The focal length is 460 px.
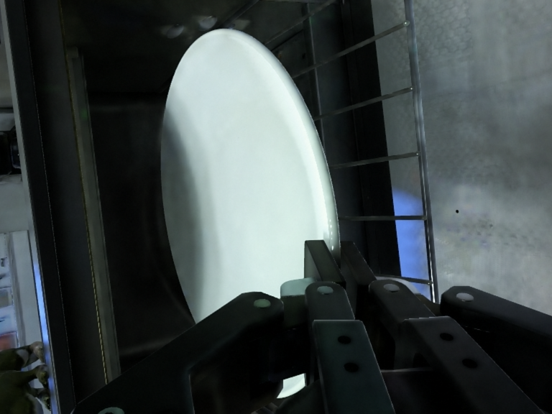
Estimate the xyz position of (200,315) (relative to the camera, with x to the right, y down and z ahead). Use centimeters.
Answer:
(-4.6, 6.6, 27.6)

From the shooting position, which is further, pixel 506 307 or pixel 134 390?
pixel 506 307

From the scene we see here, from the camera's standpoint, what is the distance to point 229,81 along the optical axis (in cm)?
22.3

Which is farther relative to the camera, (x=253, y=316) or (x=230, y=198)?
(x=230, y=198)

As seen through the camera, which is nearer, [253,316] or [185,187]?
[253,316]

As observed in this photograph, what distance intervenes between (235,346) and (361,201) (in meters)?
0.192

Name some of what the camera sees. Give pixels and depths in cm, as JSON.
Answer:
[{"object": "wire rack", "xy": [418, 118], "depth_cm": 16.8}]

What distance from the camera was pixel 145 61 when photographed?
344 mm

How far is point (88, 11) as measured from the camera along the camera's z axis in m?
0.247

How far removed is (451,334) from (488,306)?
2.5 cm

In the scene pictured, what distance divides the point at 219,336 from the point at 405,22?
13.0 centimetres

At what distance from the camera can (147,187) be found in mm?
458

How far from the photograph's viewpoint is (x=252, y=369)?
0.382 feet

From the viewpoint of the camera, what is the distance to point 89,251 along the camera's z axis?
22.2 cm

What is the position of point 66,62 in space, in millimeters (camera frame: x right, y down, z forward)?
(-102, -70, 219)

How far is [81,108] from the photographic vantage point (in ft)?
0.982

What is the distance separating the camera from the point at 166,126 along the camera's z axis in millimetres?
276

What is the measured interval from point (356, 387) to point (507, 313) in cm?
5.5
